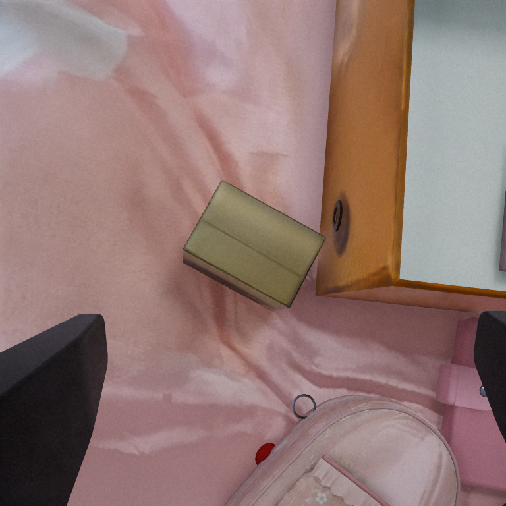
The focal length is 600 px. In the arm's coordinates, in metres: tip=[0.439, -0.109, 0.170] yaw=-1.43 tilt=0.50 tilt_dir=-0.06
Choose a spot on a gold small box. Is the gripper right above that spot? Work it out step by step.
Gold small box: pixel (269, 242)
Spot straight below the gripper: (216, 334)
Offset right in the image: about 0.021 m
Offset up in the image: about 0.044 m
Image right, in the arm's axes = (cos(yaw), sin(yaw)) = (cos(-1.43), sin(-1.43)) = (0.140, -0.990)
Image up, in the arm's axes = (-sin(yaw), cos(yaw)) = (0.990, 0.140)
Move = offset right * image right + offset up * image up = 0.021 * (0.140, -0.990) + 0.044 * (0.990, 0.140) = (0.046, -0.015) m
Target = tip + move = (0.439, -0.109) + (0.046, -0.015) = (0.485, -0.124) m
Distance to move = sqrt(0.046^2 + (-0.015)^2) = 0.048 m
Lined up (within 0.02 m)? 0.048 >= 0.02, so no
